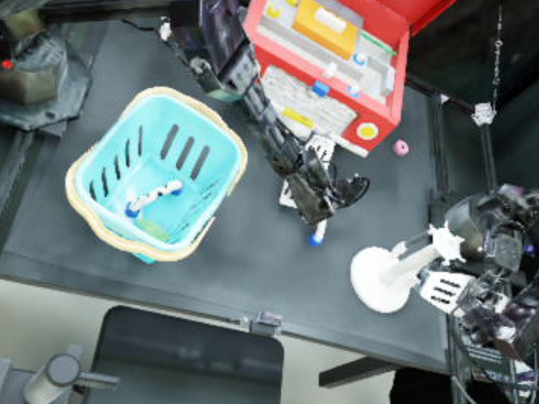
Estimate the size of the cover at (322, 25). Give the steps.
Real size: about 12.2 cm
Opposite edges: (296, 10), (354, 45)
Size in pixels = sqrt((354 - 296)^2 + (45 - 10)^2) = 68 px
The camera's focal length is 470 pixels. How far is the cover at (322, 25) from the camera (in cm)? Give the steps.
Distance from the camera = focal length * real size / size in pixels = 470 * 12.2 / 68 = 84.3 cm
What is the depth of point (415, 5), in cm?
90.7
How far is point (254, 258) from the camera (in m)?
0.85
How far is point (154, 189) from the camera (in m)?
0.81
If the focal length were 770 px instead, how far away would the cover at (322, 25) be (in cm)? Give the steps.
Distance from the camera = focal length * real size / size in pixels = 770 * 12.2 / 68 = 138.1 cm
